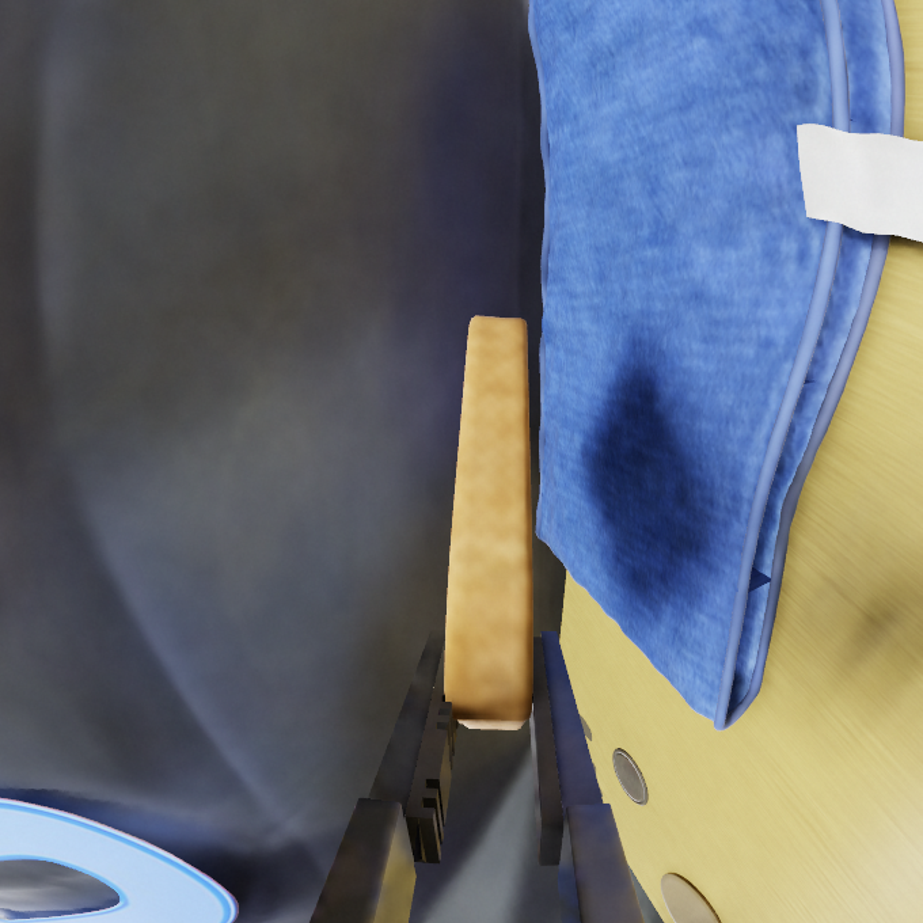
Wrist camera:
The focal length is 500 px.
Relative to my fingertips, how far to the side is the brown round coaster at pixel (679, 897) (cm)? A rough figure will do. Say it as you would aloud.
Fifteen centimetres right
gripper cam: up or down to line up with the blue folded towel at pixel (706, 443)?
Up
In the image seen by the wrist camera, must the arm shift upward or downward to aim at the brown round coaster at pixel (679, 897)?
Down
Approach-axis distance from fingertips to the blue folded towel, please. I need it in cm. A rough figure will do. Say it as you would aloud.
Eight centimetres
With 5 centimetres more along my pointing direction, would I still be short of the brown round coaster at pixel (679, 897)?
Yes
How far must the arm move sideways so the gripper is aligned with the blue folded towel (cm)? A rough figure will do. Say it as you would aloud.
Eight centimetres right
